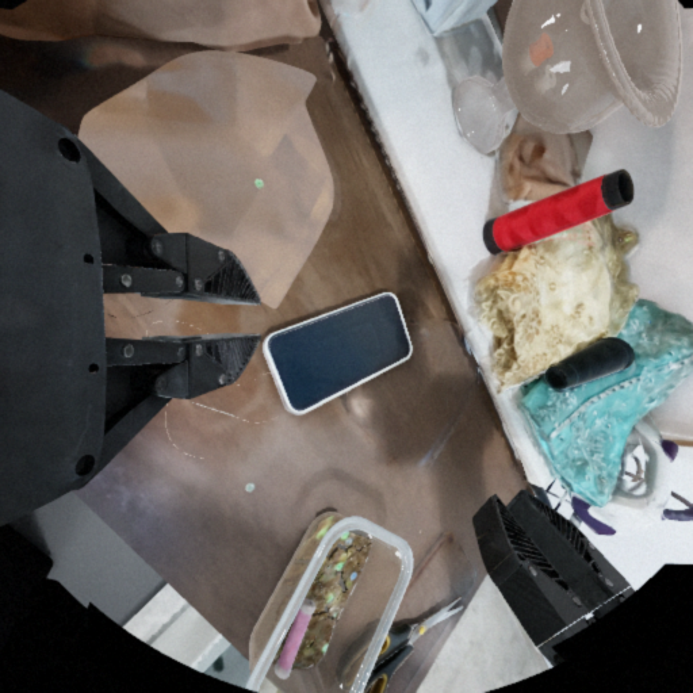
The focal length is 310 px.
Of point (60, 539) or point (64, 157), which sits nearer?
point (64, 157)

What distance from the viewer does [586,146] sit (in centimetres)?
44.8

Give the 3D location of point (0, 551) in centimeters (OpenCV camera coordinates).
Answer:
(-58.1, 34.4, 52.1)

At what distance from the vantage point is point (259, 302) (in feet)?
0.62

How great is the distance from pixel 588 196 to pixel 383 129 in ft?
0.65

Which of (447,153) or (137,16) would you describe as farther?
(447,153)

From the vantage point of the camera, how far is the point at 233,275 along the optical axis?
161 millimetres

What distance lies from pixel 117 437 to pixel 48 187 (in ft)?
0.24

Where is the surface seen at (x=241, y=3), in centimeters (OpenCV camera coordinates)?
(-7.3, -23.7, 21.4)

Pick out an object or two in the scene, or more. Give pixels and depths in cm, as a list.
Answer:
- gold lace fabric (558, 280): 36.7 cm
- clear pedestal bowl (636, 53): 29.1 cm
- clear plastic sequin container (267, 635): 24.6 cm
- small pink thread spool (284, 665): 26.3 cm
- red thread cone (529, 224): 32.2 cm
- white-edged phone (305, 381): 28.9 cm

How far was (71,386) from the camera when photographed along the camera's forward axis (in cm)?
6.6

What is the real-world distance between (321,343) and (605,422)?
0.42 meters

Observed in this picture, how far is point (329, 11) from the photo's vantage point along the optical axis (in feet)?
0.93

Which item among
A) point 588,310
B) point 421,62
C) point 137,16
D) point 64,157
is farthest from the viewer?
point 588,310

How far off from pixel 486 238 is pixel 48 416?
404 mm

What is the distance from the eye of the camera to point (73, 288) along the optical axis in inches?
2.59

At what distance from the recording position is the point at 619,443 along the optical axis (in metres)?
0.44

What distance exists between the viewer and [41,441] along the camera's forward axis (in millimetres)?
60
